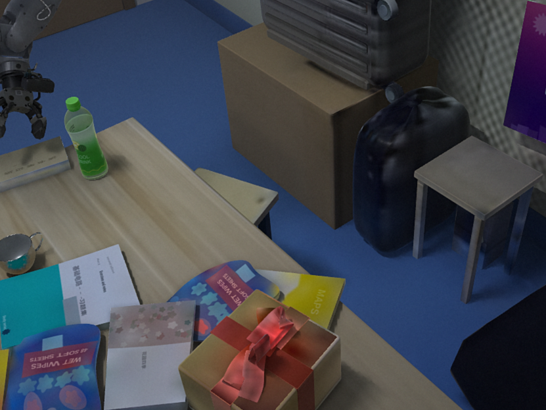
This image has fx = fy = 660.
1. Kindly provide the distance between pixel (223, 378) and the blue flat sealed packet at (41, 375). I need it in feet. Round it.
Roughly 1 foot
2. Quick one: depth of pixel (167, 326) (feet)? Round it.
Roughly 4 feet
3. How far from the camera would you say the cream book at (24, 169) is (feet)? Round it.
Roughly 5 feet
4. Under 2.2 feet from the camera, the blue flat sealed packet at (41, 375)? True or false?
False
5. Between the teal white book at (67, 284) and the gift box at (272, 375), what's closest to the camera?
The gift box
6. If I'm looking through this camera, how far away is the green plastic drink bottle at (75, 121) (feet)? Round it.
Roughly 5 feet
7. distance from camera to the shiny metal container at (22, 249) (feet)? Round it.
Roughly 5 feet
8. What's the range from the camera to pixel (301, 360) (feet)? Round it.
Roughly 3 feet
